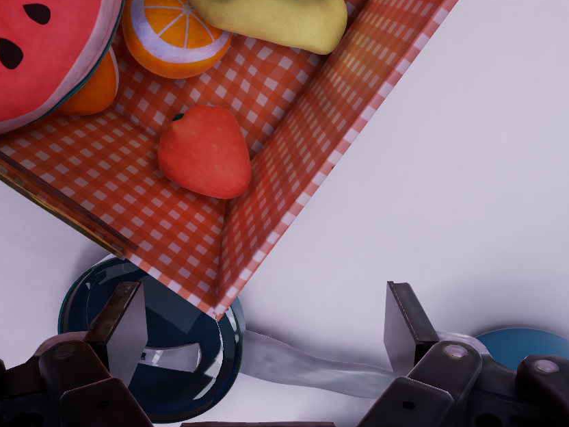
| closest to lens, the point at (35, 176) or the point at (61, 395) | The point at (61, 395) |
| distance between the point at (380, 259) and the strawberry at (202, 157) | 13.0 centimeters |
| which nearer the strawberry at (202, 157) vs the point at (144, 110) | The strawberry at (202, 157) |
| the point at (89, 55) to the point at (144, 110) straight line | 8.7 centimeters |
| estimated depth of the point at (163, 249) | 25.0 centimeters |
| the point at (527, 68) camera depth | 29.3 centimeters |
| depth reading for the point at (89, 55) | 22.5 centimeters |
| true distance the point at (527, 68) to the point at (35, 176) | 25.2 centimeters |
